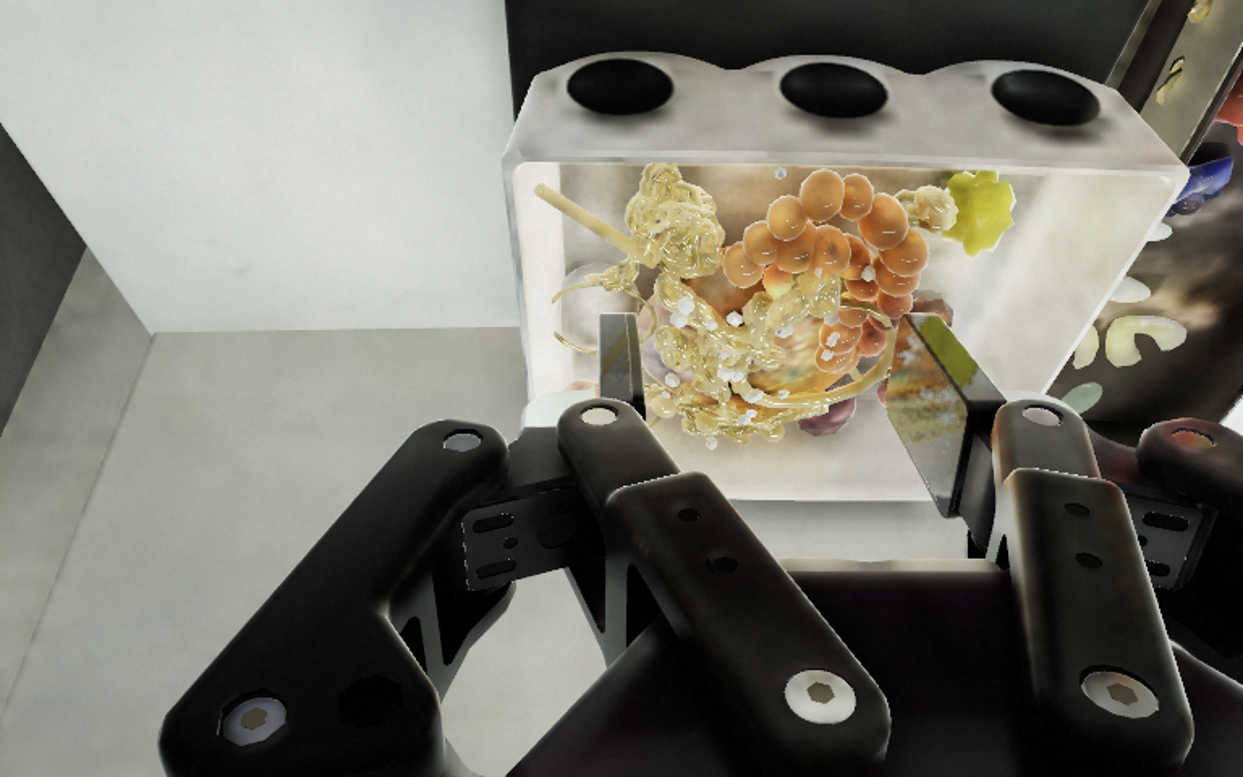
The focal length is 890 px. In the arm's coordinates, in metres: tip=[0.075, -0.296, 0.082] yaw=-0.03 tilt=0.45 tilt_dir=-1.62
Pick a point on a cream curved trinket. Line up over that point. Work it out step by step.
Cream curved trinket: at (1117, 353)
Spot straight below the gripper: (758, 324)
Gap right in the image ≈ 0.093 m
Gap up in the image ≈ -0.031 m
Image right, in the arm's axes = (cos(yaw), sin(yaw)) = (cos(-0.03), sin(-0.03)) = (1.000, -0.030)
Image up, in the arm's axes = (-sin(yaw), cos(yaw)) = (0.030, 1.000)
Move = gap right · image right + gap up · image up = 0.093 · (1.000, -0.030) + (-0.031) · (0.030, 1.000) = (0.092, -0.034) m
New position = tip + move = (0.075, -0.296) + (0.092, -0.034) = (0.167, -0.330) m
Distance to move = √(0.092² + (-0.034)²) = 0.098 m
Already lined up (within 0.02 m)? 0.098 ≥ 0.02, so no
